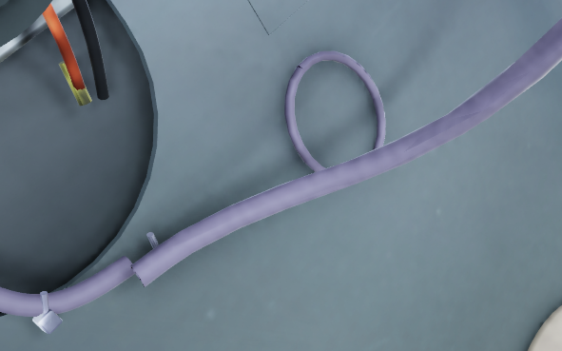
Tell me how far it is between the light purple ring near (310, 59) and the point at (17, 315). I need it in inches. A rough figure will do. Answer in a sentence.
They're about 5 inches apart.
Which is the closer of the two, the point at (17, 315) or the light purple ring near (310, 59)? Answer in a sentence.
That would be the point at (17, 315).
What's the range from the camera to the point at (409, 191)? I need it in inches. A rough figure will do. Tell me briefly.
Looks like 12 inches.
Range to the point at (177, 213)? I need it in inches. A rough figure will do. Tell me briefly.
Maybe 9 inches.
Give me the range from the camera to the point at (431, 306). I need it in inches. A rough figure will do. Answer in a sentence.
Its depth is about 12 inches.
between the point at (467, 263) and the point at (250, 12) which is further from camera
Answer in a sentence.
That's the point at (467, 263).
is the point at (224, 127) closer than 20 inches to the camera
Answer yes or no.
yes
distance from the point at (467, 263) to the point at (250, 12)? I need it in inches. A rough figure will do. Tell me briefly.
About 6 inches apart.
